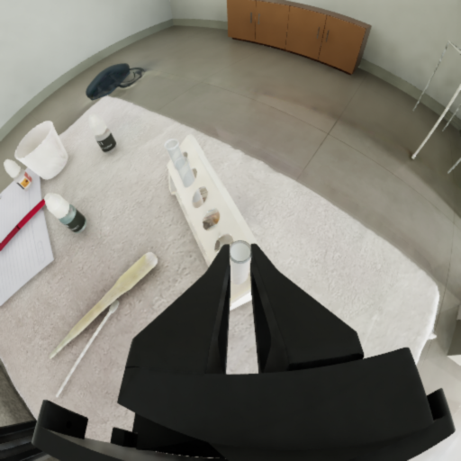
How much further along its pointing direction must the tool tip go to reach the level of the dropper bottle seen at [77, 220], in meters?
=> Approx. 0.08 meters.
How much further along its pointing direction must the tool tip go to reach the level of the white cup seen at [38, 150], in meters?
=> Approx. 0.13 meters.
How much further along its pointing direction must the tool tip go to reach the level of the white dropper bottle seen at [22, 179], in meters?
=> Approx. 0.13 meters.
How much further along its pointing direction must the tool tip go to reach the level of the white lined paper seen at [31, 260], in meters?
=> Approx. 0.05 meters.
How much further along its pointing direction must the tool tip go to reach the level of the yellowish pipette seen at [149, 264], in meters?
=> Approx. 0.04 meters.
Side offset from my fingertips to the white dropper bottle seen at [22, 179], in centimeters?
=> 30 centimeters to the left to line up with the white dropper bottle seen at [22, 179].
